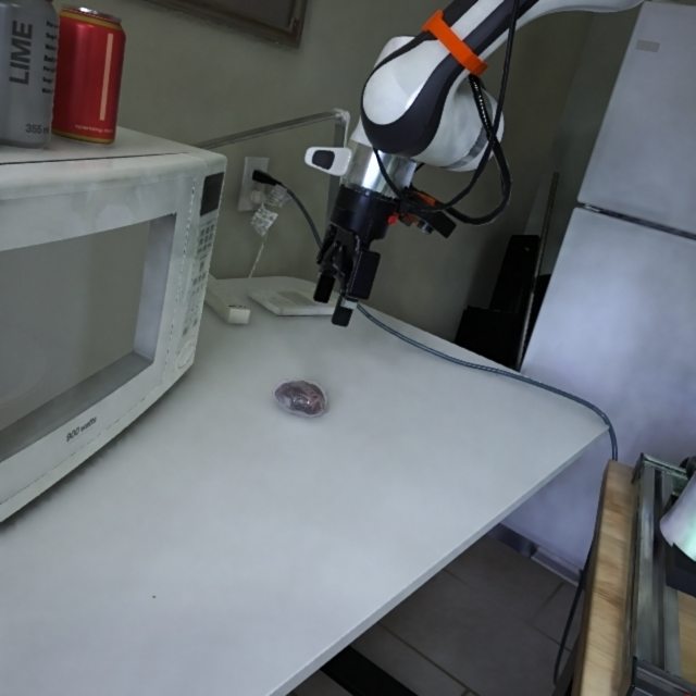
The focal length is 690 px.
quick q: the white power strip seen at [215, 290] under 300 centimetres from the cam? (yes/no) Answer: Yes.
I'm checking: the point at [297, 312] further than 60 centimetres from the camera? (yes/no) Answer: Yes.
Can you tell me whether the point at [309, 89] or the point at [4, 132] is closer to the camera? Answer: The point at [4, 132].
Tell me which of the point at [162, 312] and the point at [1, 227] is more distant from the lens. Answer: The point at [162, 312].
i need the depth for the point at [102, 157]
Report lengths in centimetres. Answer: 63.1 centimetres.
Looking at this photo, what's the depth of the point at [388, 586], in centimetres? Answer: 63.7 centimetres.
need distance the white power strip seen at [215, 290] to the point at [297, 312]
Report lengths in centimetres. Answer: 16.1 centimetres.
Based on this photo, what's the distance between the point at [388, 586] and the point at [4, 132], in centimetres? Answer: 51.5 centimetres.
